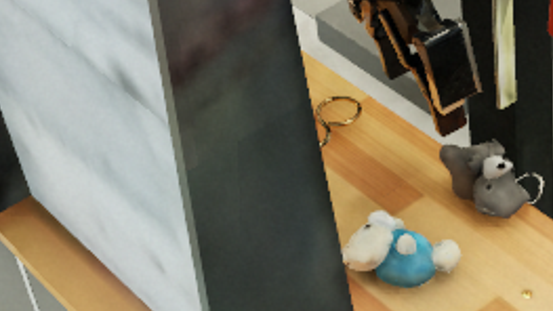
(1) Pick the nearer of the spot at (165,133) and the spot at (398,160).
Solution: the spot at (165,133)
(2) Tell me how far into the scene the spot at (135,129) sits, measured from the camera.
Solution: 32.7 inches
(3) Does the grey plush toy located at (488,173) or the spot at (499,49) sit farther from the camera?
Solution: the spot at (499,49)
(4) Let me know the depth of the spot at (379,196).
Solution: 41.6 inches
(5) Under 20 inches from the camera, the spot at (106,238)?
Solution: no
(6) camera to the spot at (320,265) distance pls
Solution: 31.7 inches
